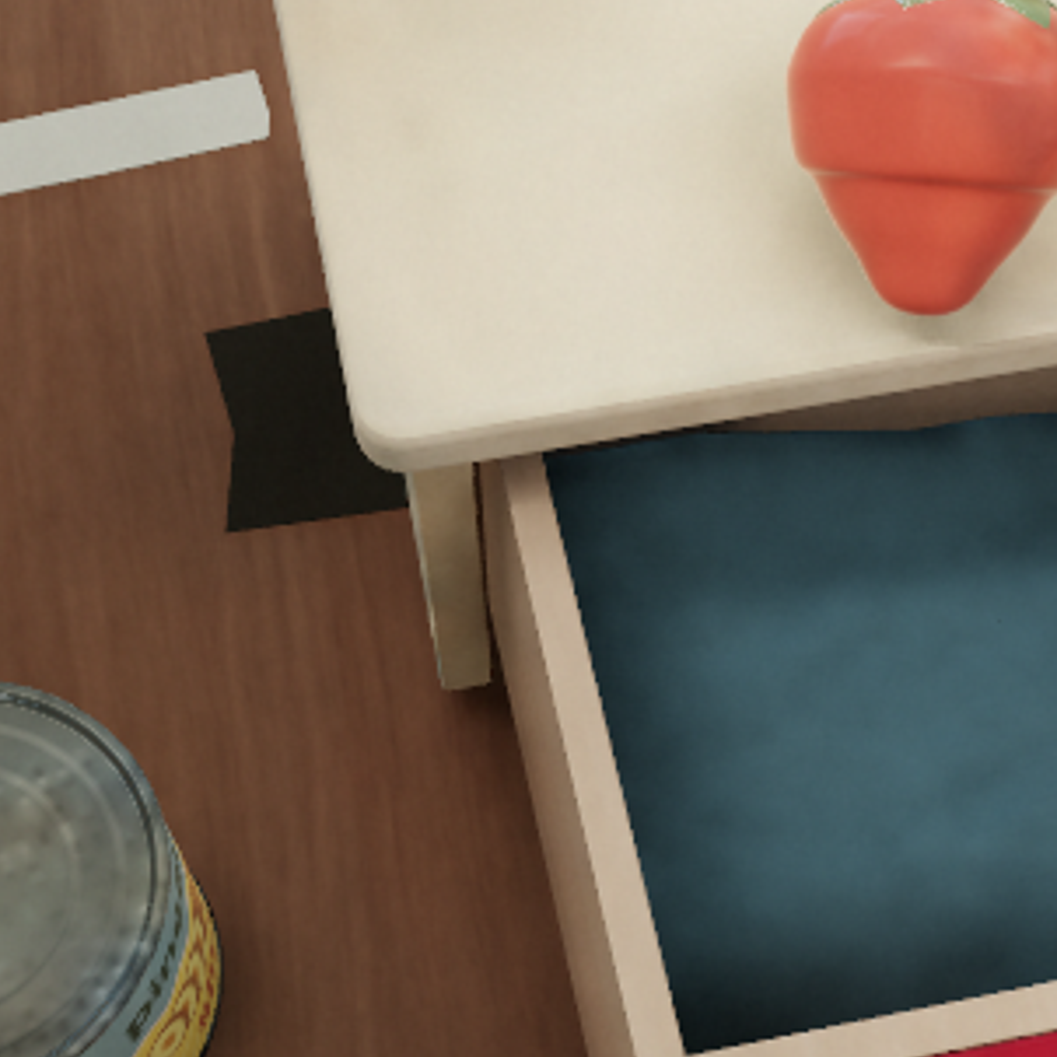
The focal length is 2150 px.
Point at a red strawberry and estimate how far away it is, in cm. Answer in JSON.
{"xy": [1009, 92], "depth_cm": 26.1}
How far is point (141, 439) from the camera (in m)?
0.396
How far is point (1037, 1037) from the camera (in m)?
0.265
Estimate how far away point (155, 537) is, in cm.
38.8
